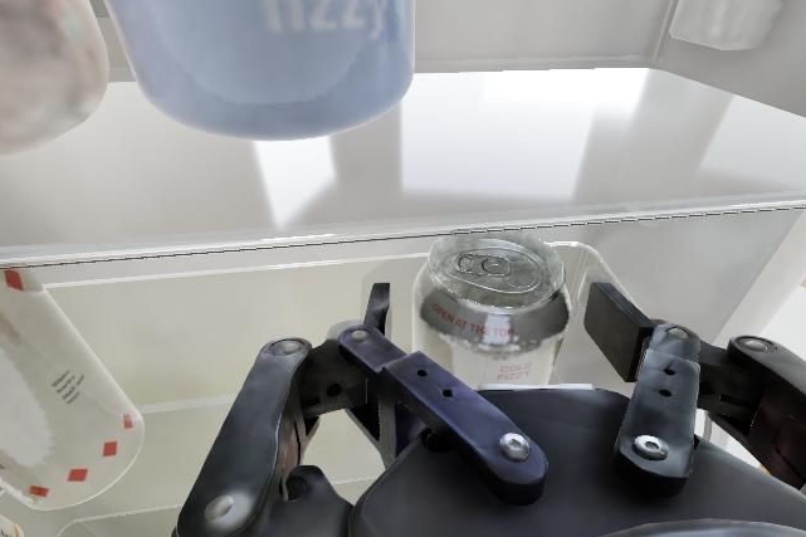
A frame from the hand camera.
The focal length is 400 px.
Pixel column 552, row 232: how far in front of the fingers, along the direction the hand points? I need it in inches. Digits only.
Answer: 2.1
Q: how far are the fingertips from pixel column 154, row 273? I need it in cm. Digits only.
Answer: 16.3
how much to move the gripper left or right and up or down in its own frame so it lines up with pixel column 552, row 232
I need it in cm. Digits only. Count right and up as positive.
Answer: 4.7, 1.1
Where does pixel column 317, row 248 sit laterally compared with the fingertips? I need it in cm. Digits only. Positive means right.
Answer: -7.9
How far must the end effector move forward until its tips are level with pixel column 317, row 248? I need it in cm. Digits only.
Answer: 3.8
